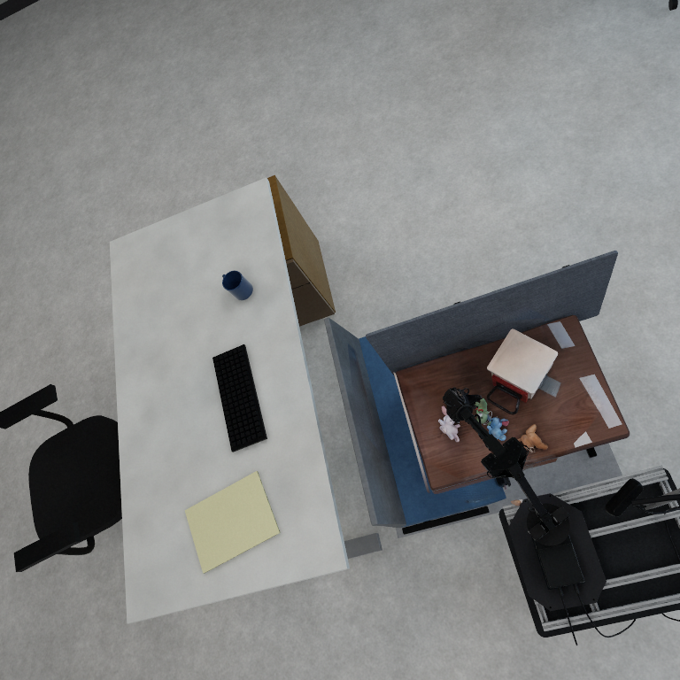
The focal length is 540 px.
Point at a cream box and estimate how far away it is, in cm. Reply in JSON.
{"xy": [529, 373], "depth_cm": 158.5}
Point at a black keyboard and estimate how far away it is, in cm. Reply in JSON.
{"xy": [238, 403], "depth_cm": 186.2}
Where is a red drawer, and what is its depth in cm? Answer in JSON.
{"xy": [521, 393], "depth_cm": 158.6}
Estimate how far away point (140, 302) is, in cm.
217.6
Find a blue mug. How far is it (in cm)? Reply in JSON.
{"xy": [235, 289], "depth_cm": 194.0}
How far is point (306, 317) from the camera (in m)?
2.661
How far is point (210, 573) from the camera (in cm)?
170.1
